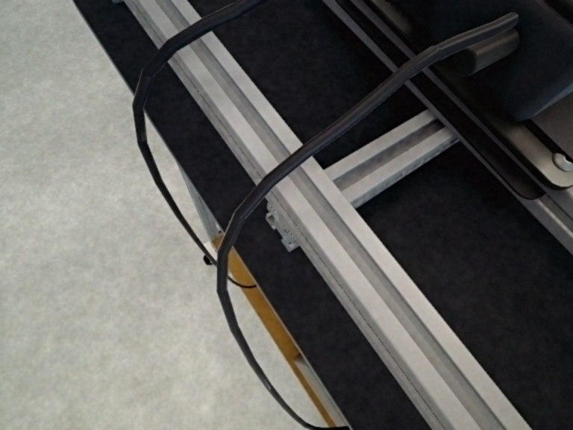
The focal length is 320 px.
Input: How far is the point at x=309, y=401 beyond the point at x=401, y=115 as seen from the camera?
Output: Approximately 50.2 centimetres.
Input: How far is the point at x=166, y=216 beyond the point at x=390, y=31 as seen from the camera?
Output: Approximately 65.2 centimetres.
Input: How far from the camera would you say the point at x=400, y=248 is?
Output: Its depth is about 14.8 centimetres.
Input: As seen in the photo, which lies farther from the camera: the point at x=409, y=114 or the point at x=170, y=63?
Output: The point at x=409, y=114, it's more distant.
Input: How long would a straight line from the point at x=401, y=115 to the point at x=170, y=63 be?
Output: Estimated: 12.3 centimetres.
